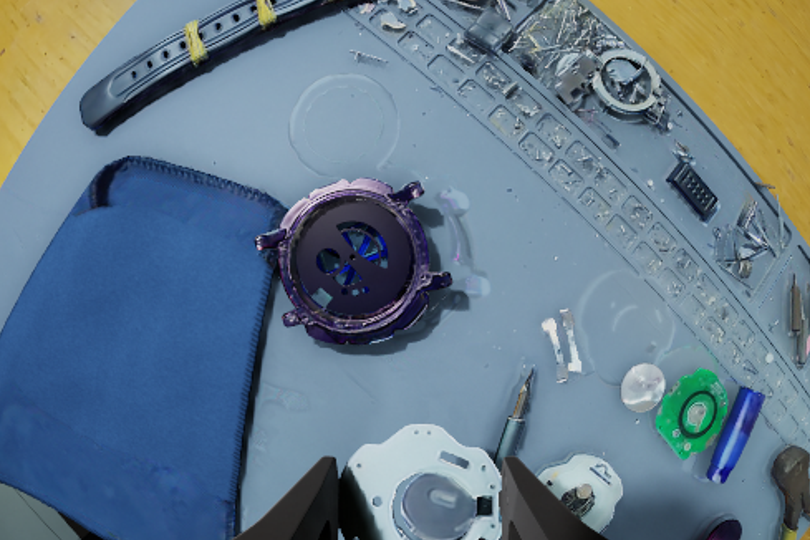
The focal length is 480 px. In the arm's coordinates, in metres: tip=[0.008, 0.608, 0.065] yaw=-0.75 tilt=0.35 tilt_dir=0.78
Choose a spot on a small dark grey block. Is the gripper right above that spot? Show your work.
Small dark grey block: pixel (501, 32)
Where the gripper would land: (416, 397)
Offset right in the picture ≈ 0.030 m
Offset up in the picture ≈ 0.133 m
Picture right, in the arm's axes = (cos(yaw), sin(yaw)) = (cos(-0.75), sin(-0.75)) = (0.732, -0.682)
Picture up, in the arm's axes = (-sin(yaw), cos(yaw)) = (0.682, 0.732)
Move = offset right × picture right + offset up × picture up = 0.030 × (0.732, -0.682) + 0.133 × (0.682, 0.732) = (0.113, 0.077) m
Goal = tip + move = (0.008, 0.608) + (0.113, 0.077) = (0.121, 0.685) m
Distance to move = √(0.113² + 0.077²) = 0.137 m
Lined up (within 0.02 m)? 0.137 ≥ 0.02, so no
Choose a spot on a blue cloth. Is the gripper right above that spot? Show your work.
Blue cloth: pixel (153, 390)
Where the gripper would land: (416, 397)
Offset right in the picture ≈ -0.102 m
Offset up in the picture ≈ 0.001 m
Picture right, in the arm's axes = (cos(yaw), sin(yaw)) = (cos(-0.75), sin(-0.75)) = (0.732, -0.682)
Picture up, in the arm's axes = (-sin(yaw), cos(yaw)) = (0.682, 0.732)
Move = offset right × picture right + offset up × picture up = -0.102 × (0.732, -0.682) + 0.001 × (0.682, 0.732) = (-0.074, 0.070) m
Goal = tip + move = (0.008, 0.608) + (-0.074, 0.070) = (-0.066, 0.678) m
Distance to move = √((-0.074)² + 0.070²) = 0.102 m
Lined up (within 0.02 m)? 0.102 ≥ 0.02, so no
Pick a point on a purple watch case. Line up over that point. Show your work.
Purple watch case: pixel (307, 308)
Where the gripper would land: (416, 397)
Offset right in the picture ≈ -0.035 m
Offset up in the picture ≈ 0.034 m
Picture right, in the arm's axes = (cos(yaw), sin(yaw)) = (cos(-0.75), sin(-0.75)) = (0.732, -0.682)
Picture up, in the arm's axes = (-sin(yaw), cos(yaw)) = (0.682, 0.732)
Move = offset right × picture right + offset up × picture up = -0.035 × (0.732, -0.682) + 0.034 × (0.682, 0.732) = (-0.002, 0.049) m
Goal = tip + move = (0.008, 0.608) + (-0.002, 0.049) = (0.006, 0.657) m
Distance to move = √((-0.002)² + 0.049²) = 0.049 m
Lined up already (within 0.02 m)? 0.049 ≥ 0.02, so no
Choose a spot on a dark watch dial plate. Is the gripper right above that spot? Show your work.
Dark watch dial plate: pixel (328, 234)
Where the gripper would land: (416, 397)
Offset right in the picture ≈ -0.029 m
Offset up in the picture ≈ 0.059 m
Picture right, in the arm's axes = (cos(yaw), sin(yaw)) = (cos(-0.75), sin(-0.75)) = (0.732, -0.682)
Picture up, in the arm's axes = (-sin(yaw), cos(yaw)) = (0.682, 0.732)
Move = offset right × picture right + offset up × picture up = -0.029 × (0.732, -0.682) + 0.059 × (0.682, 0.732) = (0.019, 0.063) m
Goal = tip + move = (0.008, 0.608) + (0.019, 0.063) = (0.027, 0.671) m
Distance to move = √(0.019² + 0.063²) = 0.066 m
Lined up (within 0.02 m)? 0.066 ≥ 0.02, so no
